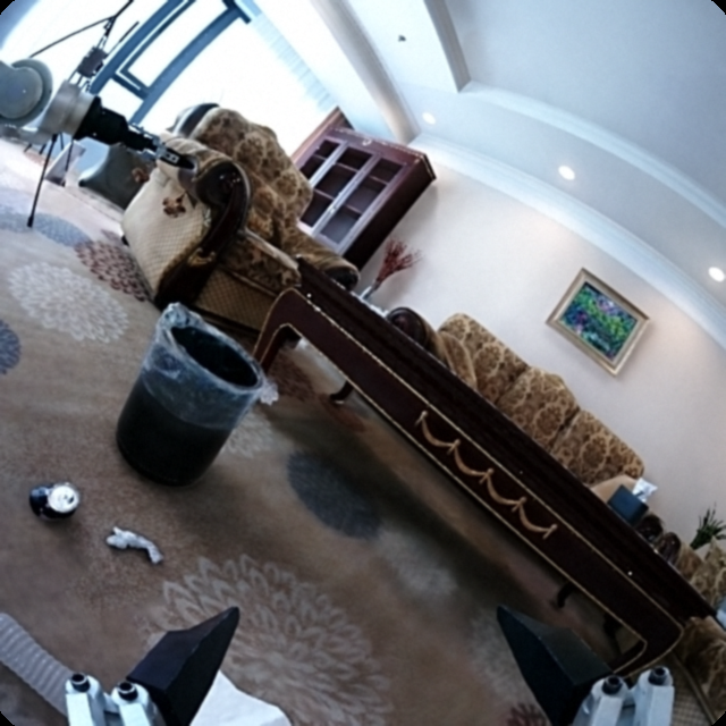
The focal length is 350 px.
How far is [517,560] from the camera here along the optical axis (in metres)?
1.442

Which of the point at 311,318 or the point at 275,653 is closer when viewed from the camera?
the point at 275,653

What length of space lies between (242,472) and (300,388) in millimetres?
863

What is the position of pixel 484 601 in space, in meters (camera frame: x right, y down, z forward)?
(0.412, 0.807, 0.930)

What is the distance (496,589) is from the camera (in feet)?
3.453

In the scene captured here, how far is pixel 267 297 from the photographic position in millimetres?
1675

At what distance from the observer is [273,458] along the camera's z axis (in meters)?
0.967

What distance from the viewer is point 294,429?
123.1cm

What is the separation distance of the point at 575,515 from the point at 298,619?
0.668 metres

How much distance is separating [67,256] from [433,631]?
1.751 metres

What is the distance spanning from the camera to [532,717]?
0.470 m

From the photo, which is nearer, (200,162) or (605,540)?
(605,540)

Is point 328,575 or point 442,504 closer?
point 328,575

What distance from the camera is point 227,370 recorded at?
736 mm

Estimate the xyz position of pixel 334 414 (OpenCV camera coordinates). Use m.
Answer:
(-0.140, 0.250, 1.662)

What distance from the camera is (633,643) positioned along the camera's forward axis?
87.2cm

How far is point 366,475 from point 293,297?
718mm

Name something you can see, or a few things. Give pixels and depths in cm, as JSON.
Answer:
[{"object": "black trash bin", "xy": [142, 436], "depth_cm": 53.3}, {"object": "crushed dark can", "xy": [50, 509], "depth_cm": 32.7}, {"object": "crumpled white tissue", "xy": [134, 541], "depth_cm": 41.5}]
